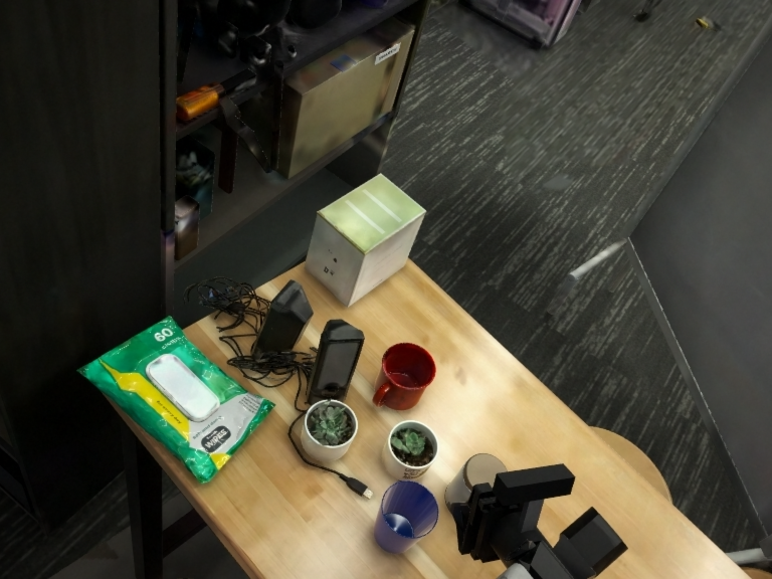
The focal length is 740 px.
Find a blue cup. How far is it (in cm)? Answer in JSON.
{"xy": [411, 520], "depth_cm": 110.4}
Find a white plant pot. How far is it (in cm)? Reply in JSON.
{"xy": [400, 454], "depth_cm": 113.5}
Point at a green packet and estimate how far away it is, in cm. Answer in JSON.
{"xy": [184, 392], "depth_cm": 111.3}
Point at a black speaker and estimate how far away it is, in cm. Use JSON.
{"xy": [275, 327], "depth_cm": 112.8}
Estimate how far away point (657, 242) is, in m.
2.604
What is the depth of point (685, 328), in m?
2.462
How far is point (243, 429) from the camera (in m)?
1.113
